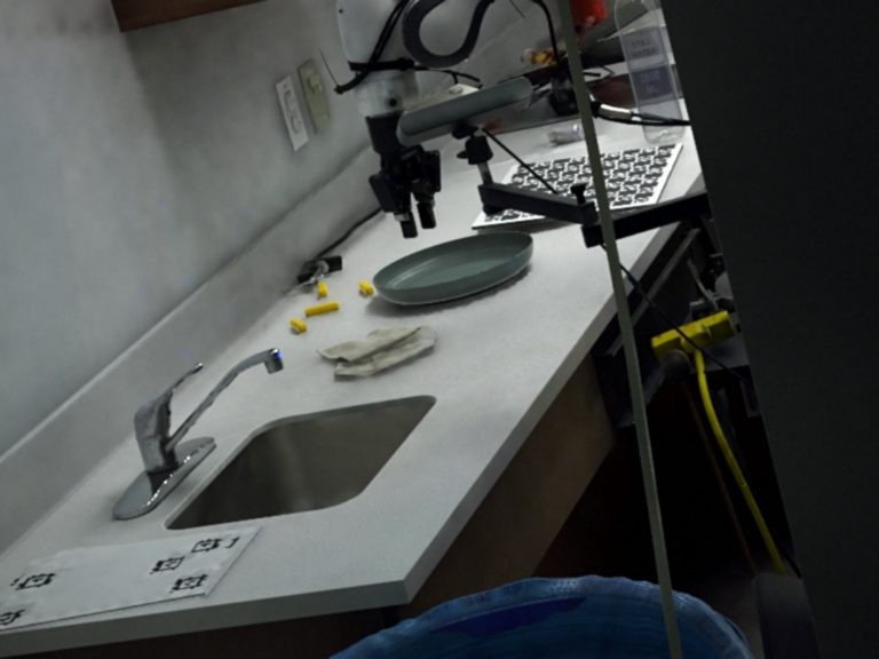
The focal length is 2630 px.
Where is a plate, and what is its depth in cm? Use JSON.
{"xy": [448, 272], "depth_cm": 400.2}
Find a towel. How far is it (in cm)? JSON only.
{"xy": [363, 356], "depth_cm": 366.1}
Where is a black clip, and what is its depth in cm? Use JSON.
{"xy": [316, 264], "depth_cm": 420.0}
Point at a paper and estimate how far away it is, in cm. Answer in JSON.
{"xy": [175, 570], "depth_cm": 302.9}
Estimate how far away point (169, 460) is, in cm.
335.9
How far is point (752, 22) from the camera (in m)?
1.874
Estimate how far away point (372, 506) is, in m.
3.069
